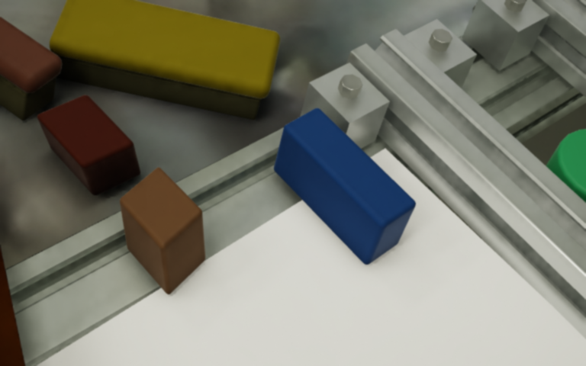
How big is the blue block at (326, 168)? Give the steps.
Real size ≈ 6.6 cm
Endpoints: (283, 126), (399, 241)
Apparent size = √((399 - 283)² + (241 - 126)²) = 163 px
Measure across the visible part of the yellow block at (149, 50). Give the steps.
Real size ≈ 9.6 cm
Endpoints: (54, 30), (273, 76)
Apparent size = √((273 - 54)² + (76 - 30)²) = 224 px
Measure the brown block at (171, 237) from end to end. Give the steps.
Real size ≈ 4.0 cm
Endpoints: (130, 190), (197, 267)
Apparent size = √((197 - 130)² + (267 - 190)²) = 102 px
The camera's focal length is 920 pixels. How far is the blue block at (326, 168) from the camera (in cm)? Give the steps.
Depth = focal length × real size / apparent size = 920 × 6.6 / 163 = 37.3 cm
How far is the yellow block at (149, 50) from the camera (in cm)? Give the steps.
Depth = focal length × real size / apparent size = 920 × 9.6 / 224 = 39.4 cm
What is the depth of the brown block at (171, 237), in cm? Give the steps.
Depth = focal length × real size / apparent size = 920 × 4.0 / 102 = 36.1 cm
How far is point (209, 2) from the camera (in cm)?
45.8
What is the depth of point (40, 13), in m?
0.433
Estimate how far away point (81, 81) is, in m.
0.410
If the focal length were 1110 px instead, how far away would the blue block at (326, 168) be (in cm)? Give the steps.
Depth = focal length × real size / apparent size = 1110 × 6.6 / 163 = 44.9 cm
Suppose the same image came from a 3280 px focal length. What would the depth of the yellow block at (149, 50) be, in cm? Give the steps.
Depth = focal length × real size / apparent size = 3280 × 9.6 / 224 = 140.6 cm
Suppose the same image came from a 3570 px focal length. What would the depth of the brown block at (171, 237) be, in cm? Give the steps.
Depth = focal length × real size / apparent size = 3570 × 4.0 / 102 = 140.0 cm
